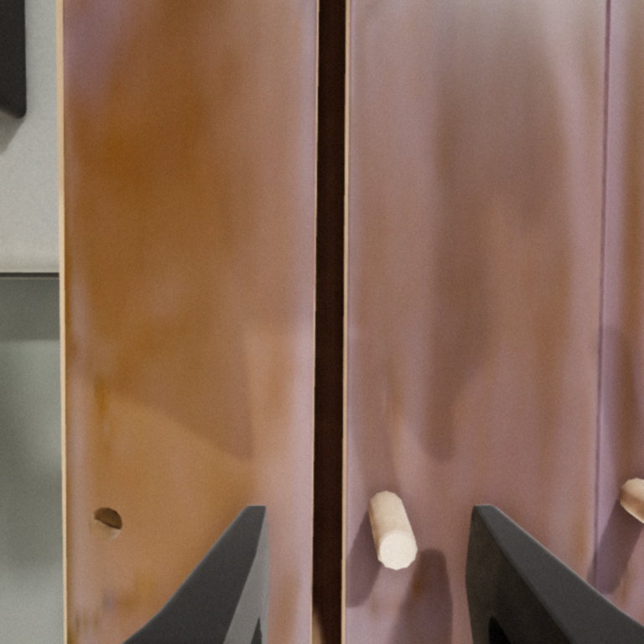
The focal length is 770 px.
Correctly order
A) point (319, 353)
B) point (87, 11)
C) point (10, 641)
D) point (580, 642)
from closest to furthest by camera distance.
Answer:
point (580, 642) < point (87, 11) < point (319, 353) < point (10, 641)

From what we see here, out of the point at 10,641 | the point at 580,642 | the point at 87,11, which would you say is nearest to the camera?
the point at 580,642

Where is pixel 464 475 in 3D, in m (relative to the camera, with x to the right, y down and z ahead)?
(0.023, 0.025, 0.122)

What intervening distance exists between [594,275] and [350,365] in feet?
0.134

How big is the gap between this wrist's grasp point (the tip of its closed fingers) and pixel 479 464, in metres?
0.024

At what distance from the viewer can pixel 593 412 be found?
0.399ft

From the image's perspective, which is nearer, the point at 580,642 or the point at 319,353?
the point at 580,642

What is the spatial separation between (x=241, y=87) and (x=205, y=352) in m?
0.042

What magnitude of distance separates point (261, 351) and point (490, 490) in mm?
43

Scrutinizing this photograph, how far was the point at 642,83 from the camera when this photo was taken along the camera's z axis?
11.9 centimetres

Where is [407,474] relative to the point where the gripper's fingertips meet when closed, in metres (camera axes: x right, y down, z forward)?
(0.007, -0.007, 0.013)

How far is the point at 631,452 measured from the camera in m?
0.122

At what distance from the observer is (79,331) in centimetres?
12.1

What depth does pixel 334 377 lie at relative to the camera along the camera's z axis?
0.473 feet

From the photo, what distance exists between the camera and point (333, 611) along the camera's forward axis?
0.481ft

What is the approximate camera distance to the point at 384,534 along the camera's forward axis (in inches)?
4.08

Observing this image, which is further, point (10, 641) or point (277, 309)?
point (10, 641)

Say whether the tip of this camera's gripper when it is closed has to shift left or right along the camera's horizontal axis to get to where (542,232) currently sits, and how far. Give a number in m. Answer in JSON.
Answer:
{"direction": "right", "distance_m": 0.028}

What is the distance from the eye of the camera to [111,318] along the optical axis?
12.1cm

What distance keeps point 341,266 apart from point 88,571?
6.8cm

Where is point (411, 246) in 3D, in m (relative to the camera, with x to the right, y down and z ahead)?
(0.014, -0.012, 0.120)

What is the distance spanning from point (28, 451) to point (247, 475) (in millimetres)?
989

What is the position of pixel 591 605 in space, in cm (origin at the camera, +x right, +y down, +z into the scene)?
(2.6, 2.7, 7.4)

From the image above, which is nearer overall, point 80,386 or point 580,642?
point 580,642

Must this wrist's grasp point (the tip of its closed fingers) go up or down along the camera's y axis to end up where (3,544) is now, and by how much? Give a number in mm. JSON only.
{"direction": "down", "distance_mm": 268}

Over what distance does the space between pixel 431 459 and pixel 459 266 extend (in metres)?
0.031

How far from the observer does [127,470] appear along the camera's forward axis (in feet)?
0.402
